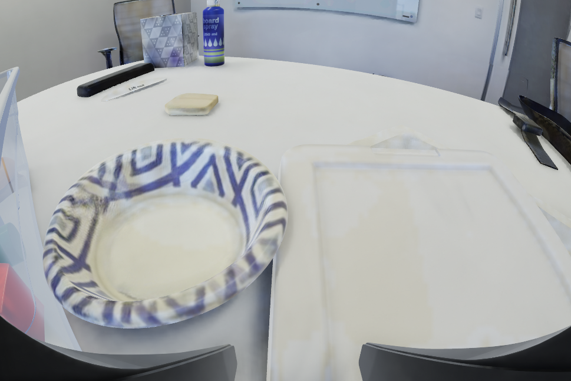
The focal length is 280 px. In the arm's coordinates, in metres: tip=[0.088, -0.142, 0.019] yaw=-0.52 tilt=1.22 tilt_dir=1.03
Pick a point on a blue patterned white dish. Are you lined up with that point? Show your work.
Blue patterned white dish: pixel (142, 236)
Going straight down, the gripper lands at: (296, 365)
Gap right in the picture ≈ -0.101 m
Gap up in the picture ≈ 0.082 m
Picture right, in the arm's axes = (cos(yaw), sin(yaw)) = (cos(-0.52), sin(-0.52)) = (0.868, -0.497)
Picture up, in the arm's axes = (-sin(yaw), cos(yaw)) = (0.497, 0.868)
Move = gap right × picture right + gap up × picture up = -0.101 × (0.868, -0.497) + 0.082 × (0.497, 0.868) = (-0.047, 0.121) m
Target = tip + move = (0.088, -0.142) + (-0.047, 0.121) = (0.041, -0.021) m
Length of the move = √((-0.047)² + 0.121²) = 0.130 m
Lined up (within 0.02 m)? 0.130 ≥ 0.02, so no
